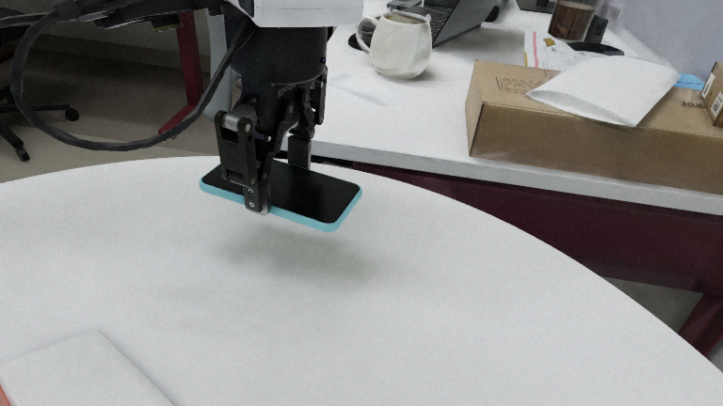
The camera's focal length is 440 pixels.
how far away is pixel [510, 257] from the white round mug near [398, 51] Around 0.482 m
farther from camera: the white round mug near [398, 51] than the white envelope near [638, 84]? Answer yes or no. Yes
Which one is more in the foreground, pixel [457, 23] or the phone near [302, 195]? The phone near [302, 195]
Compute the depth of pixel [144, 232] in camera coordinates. Around 0.445 m
